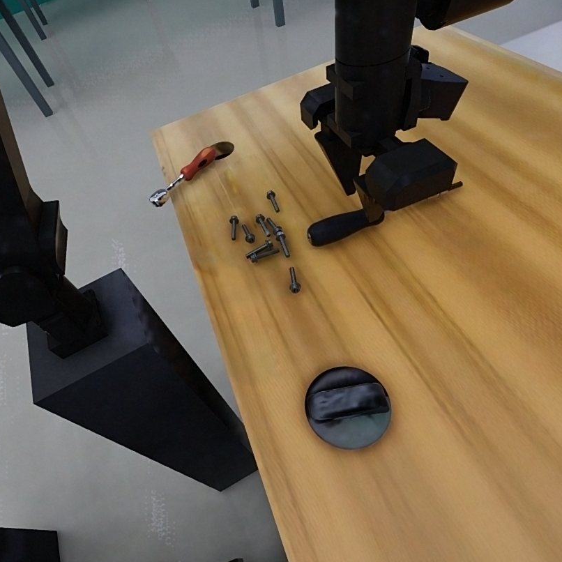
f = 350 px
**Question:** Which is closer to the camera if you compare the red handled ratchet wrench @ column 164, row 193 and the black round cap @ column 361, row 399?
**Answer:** From the camera's viewpoint, the closer of the red handled ratchet wrench @ column 164, row 193 and the black round cap @ column 361, row 399 is the black round cap.

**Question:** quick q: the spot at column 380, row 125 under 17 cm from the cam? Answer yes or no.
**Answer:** no

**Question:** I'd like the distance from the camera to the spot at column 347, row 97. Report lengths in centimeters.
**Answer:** The photo places the spot at column 347, row 97 at a depth of 30.9 cm.

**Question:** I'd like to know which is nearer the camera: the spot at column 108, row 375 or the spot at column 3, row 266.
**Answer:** In the depth comparison of the spot at column 108, row 375 and the spot at column 3, row 266, the closer one is the spot at column 3, row 266.

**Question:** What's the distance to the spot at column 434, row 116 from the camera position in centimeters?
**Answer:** The range from the camera to the spot at column 434, row 116 is 34.1 cm.

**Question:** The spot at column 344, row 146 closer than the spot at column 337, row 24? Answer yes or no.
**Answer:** no

